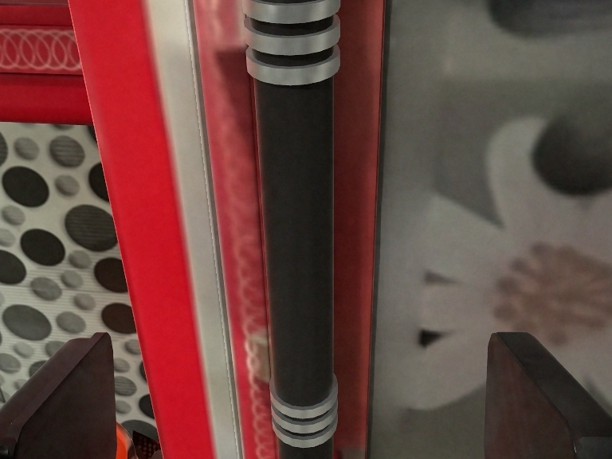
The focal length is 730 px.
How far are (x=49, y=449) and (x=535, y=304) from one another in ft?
0.438

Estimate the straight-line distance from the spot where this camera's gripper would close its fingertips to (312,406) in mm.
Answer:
65

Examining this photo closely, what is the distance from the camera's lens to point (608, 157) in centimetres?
15.8

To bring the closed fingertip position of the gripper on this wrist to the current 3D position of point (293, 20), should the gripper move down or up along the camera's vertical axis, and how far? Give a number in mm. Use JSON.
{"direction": "up", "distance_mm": 60}

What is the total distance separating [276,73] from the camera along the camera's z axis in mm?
127

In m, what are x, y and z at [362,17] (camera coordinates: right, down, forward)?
(0.011, -0.041, 0.143)

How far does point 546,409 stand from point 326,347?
91 millimetres

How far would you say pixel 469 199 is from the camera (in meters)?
0.169

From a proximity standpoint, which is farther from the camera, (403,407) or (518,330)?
(403,407)

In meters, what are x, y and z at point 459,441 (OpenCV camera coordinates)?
(0.045, 0.063, 0.217)

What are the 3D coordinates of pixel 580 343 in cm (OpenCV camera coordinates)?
(7.1, 2.9, 18.9)

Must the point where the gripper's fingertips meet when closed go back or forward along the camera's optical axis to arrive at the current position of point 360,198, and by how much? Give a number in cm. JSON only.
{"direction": "forward", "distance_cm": 5.3}

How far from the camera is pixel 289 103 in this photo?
0.430 feet

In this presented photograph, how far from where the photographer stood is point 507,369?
9.8cm

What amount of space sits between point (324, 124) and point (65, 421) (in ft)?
0.238

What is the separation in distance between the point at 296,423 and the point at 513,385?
9.4cm

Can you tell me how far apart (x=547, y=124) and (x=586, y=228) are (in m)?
0.029

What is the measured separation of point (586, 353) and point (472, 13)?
3.82 inches

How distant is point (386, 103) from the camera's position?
0.157m

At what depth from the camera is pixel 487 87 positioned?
0.500 feet

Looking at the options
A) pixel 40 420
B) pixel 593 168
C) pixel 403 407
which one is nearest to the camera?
pixel 40 420

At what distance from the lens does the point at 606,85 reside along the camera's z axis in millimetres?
149

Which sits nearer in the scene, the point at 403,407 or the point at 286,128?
the point at 286,128

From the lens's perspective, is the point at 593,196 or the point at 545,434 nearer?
the point at 545,434

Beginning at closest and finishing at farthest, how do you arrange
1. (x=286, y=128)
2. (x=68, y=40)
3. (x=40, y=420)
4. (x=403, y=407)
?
(x=40, y=420) → (x=286, y=128) → (x=403, y=407) → (x=68, y=40)

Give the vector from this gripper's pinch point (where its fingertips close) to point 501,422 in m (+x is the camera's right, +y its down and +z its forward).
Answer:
(0.028, 0.002, -0.013)

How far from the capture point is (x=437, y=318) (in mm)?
190
